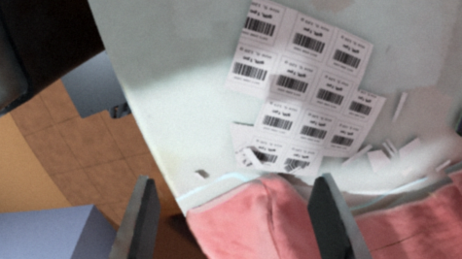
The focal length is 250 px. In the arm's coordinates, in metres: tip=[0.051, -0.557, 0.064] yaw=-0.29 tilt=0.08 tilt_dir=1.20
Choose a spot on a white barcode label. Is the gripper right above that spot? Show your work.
White barcode label: pixel (241, 139)
Going straight down, the gripper lands at: (226, 100)
Offset right in the image: about 0.015 m
Offset up in the image: about -0.037 m
Image right, in the arm's axes = (cos(yaw), sin(yaw)) = (cos(-0.29), sin(-0.29)) = (0.958, -0.286)
Image up, in the arm's axes = (-sin(yaw), cos(yaw)) = (0.286, 0.958)
Move = offset right * image right + offset up * image up = 0.015 * (0.958, -0.286) + (-0.037) * (0.286, 0.958) = (0.004, -0.040) m
New position = tip + move = (0.051, -0.557) + (0.004, -0.040) = (0.055, -0.597) m
Distance to move = sqrt(0.004^2 + (-0.040)^2) = 0.040 m
Lined up (within 0.02 m)? 0.040 >= 0.02, so no
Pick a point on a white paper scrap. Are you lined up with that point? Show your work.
White paper scrap: pixel (376, 165)
Going straight down, the gripper lands at: (226, 100)
Offset right in the image: about 0.182 m
Offset up in the image: about -0.078 m
Image right, in the arm's axes = (cos(yaw), sin(yaw)) = (cos(-0.29), sin(-0.29)) = (0.958, -0.286)
Image up, in the arm's axes = (-sin(yaw), cos(yaw)) = (0.286, 0.958)
Move = offset right * image right + offset up * image up = 0.182 * (0.958, -0.286) + (-0.078) * (0.286, 0.958) = (0.152, -0.127) m
New position = tip + move = (0.051, -0.557) + (0.152, -0.127) = (0.203, -0.684) m
Distance to move = sqrt(0.152^2 + (-0.127)^2) = 0.198 m
Lined up (within 0.02 m)? 0.198 >= 0.02, so no
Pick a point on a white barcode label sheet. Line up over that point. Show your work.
White barcode label sheet: pixel (324, 98)
Going straight down, the gripper lands at: (226, 100)
Offset right in the image: about 0.088 m
Offset up in the image: about 0.004 m
Image right, in the arm's axes = (cos(yaw), sin(yaw)) = (cos(-0.29), sin(-0.29)) = (0.958, -0.286)
Image up, in the arm's axes = (-sin(yaw), cos(yaw)) = (0.286, 0.958)
Move = offset right * image right + offset up * image up = 0.088 * (0.958, -0.286) + 0.004 * (0.286, 0.958) = (0.085, -0.021) m
New position = tip + move = (0.051, -0.557) + (0.085, -0.021) = (0.136, -0.578) m
Distance to move = sqrt(0.085^2 + (-0.021)^2) = 0.088 m
Lined up already (within 0.02 m)? 0.088 >= 0.02, so no
